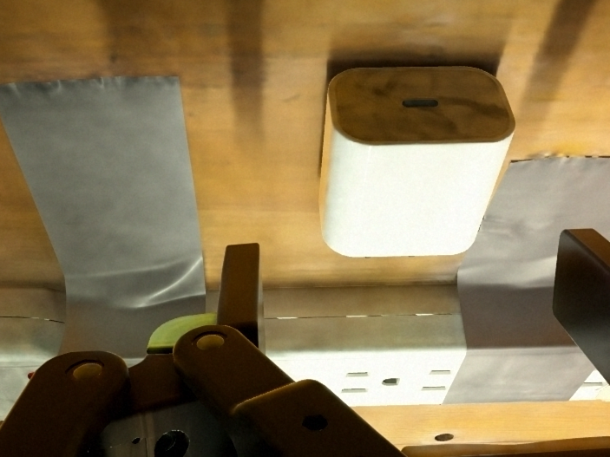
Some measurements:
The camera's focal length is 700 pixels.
From the wrist camera view, is point [513, 151] on the gripper's left side? True or false?

false

As the gripper's camera sees it, which way, up or down, to aim at point [513, 151]?

up

How far should you strafe to line up with point [434, 60]?

right: 0.010 m

